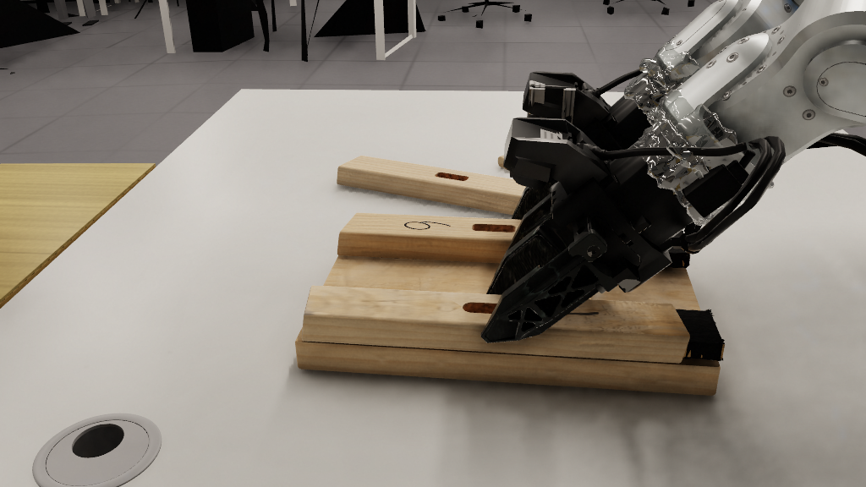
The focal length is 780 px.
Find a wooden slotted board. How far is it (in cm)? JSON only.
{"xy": [520, 368], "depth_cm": 43.7}
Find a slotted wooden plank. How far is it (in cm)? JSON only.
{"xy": [482, 235], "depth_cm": 52.6}
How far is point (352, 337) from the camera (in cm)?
44.0
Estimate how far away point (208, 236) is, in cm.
62.1
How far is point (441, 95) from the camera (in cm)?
97.4
